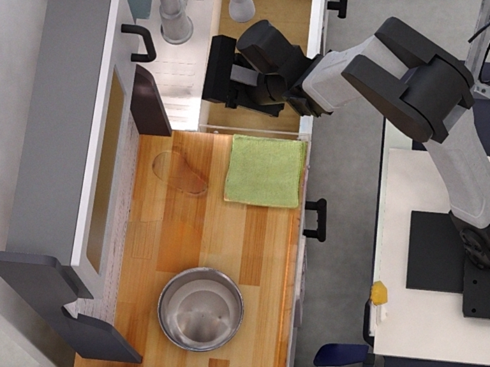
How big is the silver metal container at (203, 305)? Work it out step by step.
True size: about 11.7 cm
Edge pixels: (157, 309), (243, 309)
Apparent size = 243 - 157 = 86 px
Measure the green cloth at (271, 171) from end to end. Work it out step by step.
True size: about 10.4 cm
Edge pixels: (228, 167), (300, 175)
Apparent size = sqrt((300 - 228)^2 + (175 - 167)^2) = 72 px
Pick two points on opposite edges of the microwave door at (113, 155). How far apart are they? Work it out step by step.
True size: about 30.5 cm
Edge pixels: (92, 296), (134, 23)
Apparent size = sqrt((134 - 92)^2 + (296 - 23)^2) = 276 px
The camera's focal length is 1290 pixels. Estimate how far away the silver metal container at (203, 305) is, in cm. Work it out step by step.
Depth = focal length * true size / apparent size = 1290 * 11.7 / 86 = 175.5 cm
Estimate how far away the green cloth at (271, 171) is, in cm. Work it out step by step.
Depth = focal length * true size / apparent size = 1290 * 10.4 / 72 = 186.3 cm
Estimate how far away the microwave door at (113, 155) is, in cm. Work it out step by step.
Depth = focal length * true size / apparent size = 1290 * 30.5 / 276 = 142.6 cm
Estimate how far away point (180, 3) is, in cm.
185.7
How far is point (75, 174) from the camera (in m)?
1.338
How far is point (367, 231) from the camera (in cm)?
236.1
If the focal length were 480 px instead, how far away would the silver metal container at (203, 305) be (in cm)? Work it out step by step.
Depth = focal length * true size / apparent size = 480 * 11.7 / 86 = 65.3 cm
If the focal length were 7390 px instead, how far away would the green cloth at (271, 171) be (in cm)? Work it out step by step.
Depth = focal length * true size / apparent size = 7390 * 10.4 / 72 = 1067.4 cm
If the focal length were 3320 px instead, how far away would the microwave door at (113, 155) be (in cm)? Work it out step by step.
Depth = focal length * true size / apparent size = 3320 * 30.5 / 276 = 366.9 cm
